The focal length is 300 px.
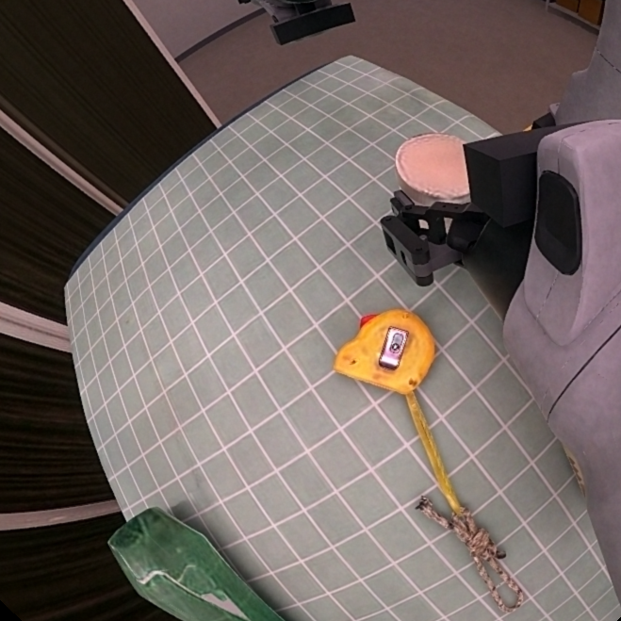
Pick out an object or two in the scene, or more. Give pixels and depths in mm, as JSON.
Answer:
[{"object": "green spray bottle", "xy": [220, 601], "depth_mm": 177}, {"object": "yellow tape measure", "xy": [397, 367], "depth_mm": 228}]

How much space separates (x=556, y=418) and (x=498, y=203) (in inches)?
3.24

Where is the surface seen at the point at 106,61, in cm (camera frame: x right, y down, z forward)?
(-60.9, -70.9, 52.8)

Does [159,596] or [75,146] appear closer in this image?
[159,596]

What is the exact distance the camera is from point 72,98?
0.520 m

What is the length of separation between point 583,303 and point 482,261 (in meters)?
0.075

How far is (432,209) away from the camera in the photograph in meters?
0.182

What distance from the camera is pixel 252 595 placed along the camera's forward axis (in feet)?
0.666

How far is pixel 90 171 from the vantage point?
0.704 m

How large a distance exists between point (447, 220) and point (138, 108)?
39.38 inches

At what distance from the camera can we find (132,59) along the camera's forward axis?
58.9 centimetres

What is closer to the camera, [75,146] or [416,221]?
[416,221]

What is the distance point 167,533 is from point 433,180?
1.274ft

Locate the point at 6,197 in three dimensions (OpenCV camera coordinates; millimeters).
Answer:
(-753, -260, 441)

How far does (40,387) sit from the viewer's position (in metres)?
0.520

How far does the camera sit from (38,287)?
538 millimetres

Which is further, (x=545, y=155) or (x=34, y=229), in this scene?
(x=34, y=229)

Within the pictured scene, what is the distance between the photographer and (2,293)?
435 mm
